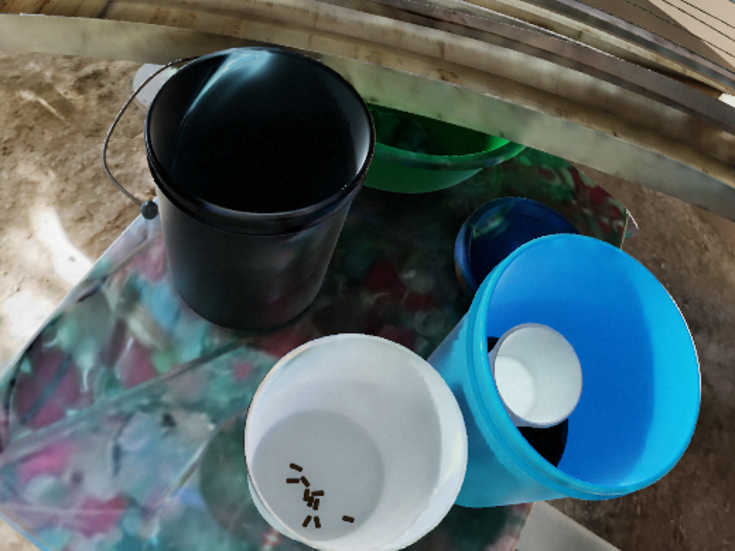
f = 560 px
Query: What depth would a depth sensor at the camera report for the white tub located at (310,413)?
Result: around 48.5cm
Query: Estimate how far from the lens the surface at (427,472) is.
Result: around 37.5cm
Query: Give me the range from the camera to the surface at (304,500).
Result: around 44.5cm
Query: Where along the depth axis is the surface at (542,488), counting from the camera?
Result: around 33.1cm
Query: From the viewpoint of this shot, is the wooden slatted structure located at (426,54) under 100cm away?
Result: yep
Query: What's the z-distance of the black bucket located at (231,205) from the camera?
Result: around 56.2cm
